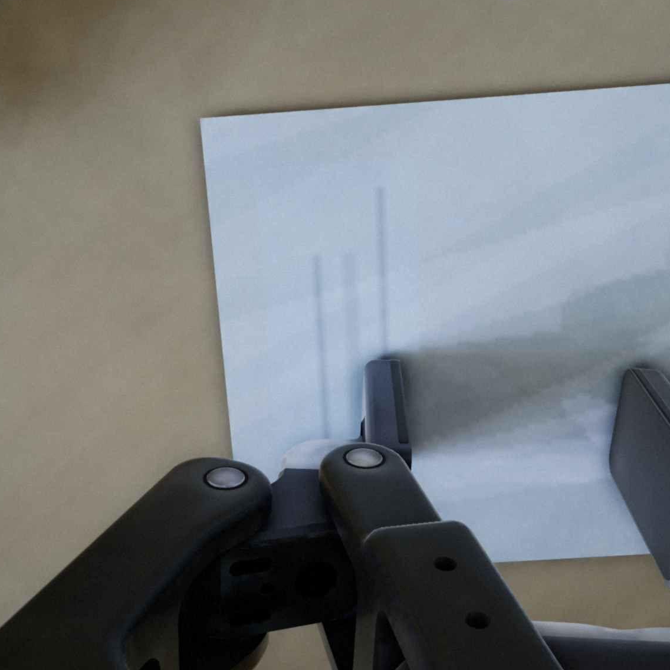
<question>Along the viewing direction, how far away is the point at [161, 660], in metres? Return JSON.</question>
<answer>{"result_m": 0.099}</answer>
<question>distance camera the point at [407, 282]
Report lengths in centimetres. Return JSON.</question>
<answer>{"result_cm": 16.0}</answer>
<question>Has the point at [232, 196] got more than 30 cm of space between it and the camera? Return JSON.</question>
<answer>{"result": false}</answer>
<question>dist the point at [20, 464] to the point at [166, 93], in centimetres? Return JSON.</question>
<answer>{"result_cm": 7.8}</answer>
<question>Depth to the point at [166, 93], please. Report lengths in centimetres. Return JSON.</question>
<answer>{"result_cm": 15.1}</answer>
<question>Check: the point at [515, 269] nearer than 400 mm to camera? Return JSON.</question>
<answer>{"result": true}</answer>
